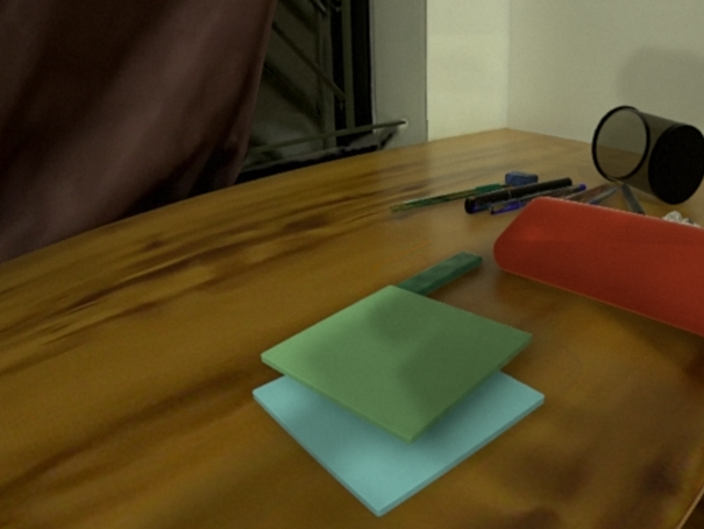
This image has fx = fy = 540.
Is the black mesh pen cup at column 661, row 157 further back in the scene than the dark green bar at column 427, row 283?
[a] Yes
[b] No

a

What's the camera depth reading for pixel column 388, row 487?
[a] 17.7 cm
[b] 29.8 cm

a

Work out how far pixel column 239, row 90 is from the camera's viewpoint.
[a] 59.7 cm
[b] 36.7 cm
[c] 22.5 cm

a

Which of these two is further from the camera: pixel column 521, row 233, pixel column 495, row 324?
[a] pixel column 521, row 233
[b] pixel column 495, row 324

a

I'd like the distance from the camera to pixel column 153, row 65.
[a] 52.6 cm
[b] 88.8 cm
[c] 149.8 cm
[d] 31.2 cm

a

Which is more close to camera, pixel column 649, row 262 or pixel column 22, row 241?
[a] pixel column 22, row 241
[b] pixel column 649, row 262

b

